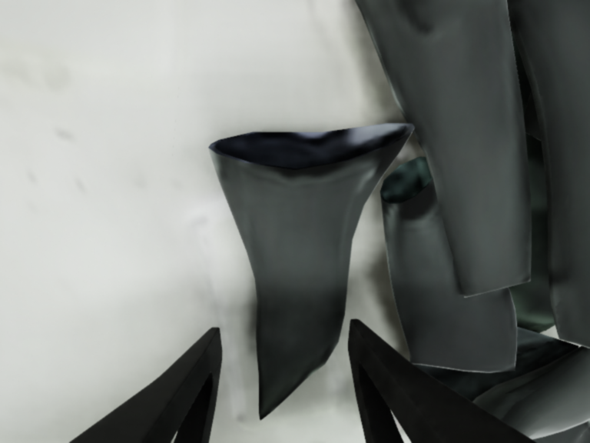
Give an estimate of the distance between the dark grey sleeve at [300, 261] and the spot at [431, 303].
Estimated: 4.6 cm.
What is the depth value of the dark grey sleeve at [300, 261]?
The dark grey sleeve at [300, 261] sits about 9.2 cm away.
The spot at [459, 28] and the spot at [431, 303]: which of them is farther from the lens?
The more distant is the spot at [431, 303].
